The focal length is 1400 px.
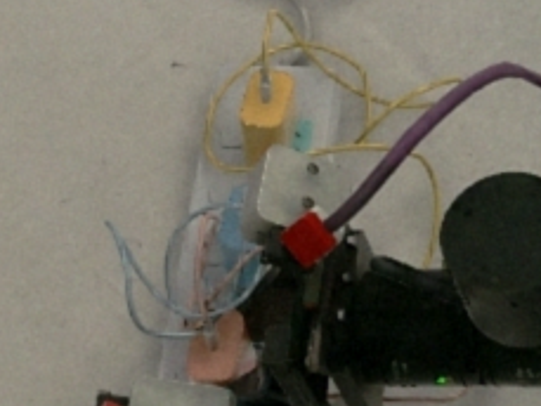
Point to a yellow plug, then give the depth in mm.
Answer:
[263,95], 818 mm

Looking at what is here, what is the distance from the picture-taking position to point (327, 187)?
2.078 ft

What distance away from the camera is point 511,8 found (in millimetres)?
953

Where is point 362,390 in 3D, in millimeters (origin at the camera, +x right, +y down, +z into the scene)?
(44, 89, 674)

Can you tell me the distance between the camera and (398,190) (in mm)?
877

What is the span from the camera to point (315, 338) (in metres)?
0.647

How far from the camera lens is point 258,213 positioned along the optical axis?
61.3 cm

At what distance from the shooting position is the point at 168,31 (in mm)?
957

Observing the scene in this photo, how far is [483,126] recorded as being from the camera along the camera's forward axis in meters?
0.901

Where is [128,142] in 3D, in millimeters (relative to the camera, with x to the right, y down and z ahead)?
(-92, -39, 907)

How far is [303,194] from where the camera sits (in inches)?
24.67
